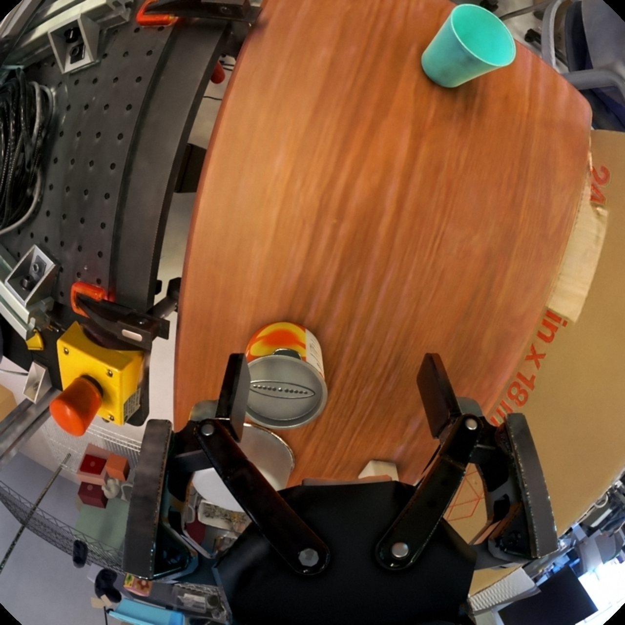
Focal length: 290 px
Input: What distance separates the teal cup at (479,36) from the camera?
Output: 11.7 cm
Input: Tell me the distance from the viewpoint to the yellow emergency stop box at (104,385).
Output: 20.0 cm
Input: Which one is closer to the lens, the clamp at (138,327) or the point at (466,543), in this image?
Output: the point at (466,543)
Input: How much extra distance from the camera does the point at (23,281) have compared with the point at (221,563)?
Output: 12.0 cm
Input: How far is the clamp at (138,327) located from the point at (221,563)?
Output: 18.1 cm
